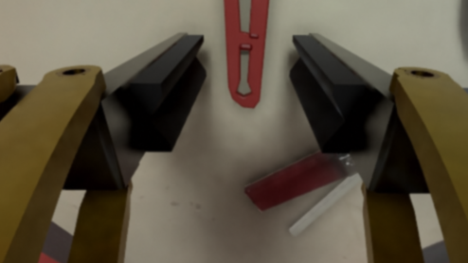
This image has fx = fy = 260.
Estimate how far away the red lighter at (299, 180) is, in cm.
17.9
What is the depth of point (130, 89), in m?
0.063
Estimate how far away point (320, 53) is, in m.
0.089
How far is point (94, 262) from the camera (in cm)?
4.5
